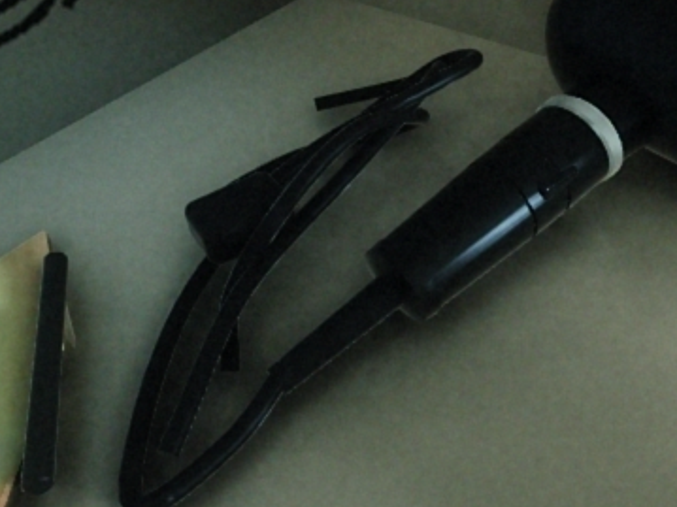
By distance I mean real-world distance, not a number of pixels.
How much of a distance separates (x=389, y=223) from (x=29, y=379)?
0.13m

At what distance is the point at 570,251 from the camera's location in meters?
0.24

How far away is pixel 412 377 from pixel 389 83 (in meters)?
0.14

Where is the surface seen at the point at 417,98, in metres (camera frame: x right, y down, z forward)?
(0.029, -0.056, 0.249)

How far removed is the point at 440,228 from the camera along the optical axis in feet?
0.71

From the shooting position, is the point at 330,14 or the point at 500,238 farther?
the point at 330,14

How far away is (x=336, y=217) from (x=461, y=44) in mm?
142

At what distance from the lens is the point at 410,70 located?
341 mm

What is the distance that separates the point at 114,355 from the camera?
23.6 centimetres

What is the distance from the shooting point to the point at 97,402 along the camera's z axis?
0.22 metres

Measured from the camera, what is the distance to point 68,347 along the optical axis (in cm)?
23.2

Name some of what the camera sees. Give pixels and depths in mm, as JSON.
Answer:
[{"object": "black bundled cable", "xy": [257, 219], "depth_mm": 228}, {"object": "thin black rod", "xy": [38, 453], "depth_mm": 195}]

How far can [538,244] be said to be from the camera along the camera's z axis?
0.818ft

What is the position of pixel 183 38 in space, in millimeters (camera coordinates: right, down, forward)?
(-81, -113, 363)

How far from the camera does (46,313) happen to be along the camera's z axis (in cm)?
22.9

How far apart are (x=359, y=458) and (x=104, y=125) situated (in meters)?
0.21

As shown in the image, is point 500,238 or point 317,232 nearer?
point 500,238
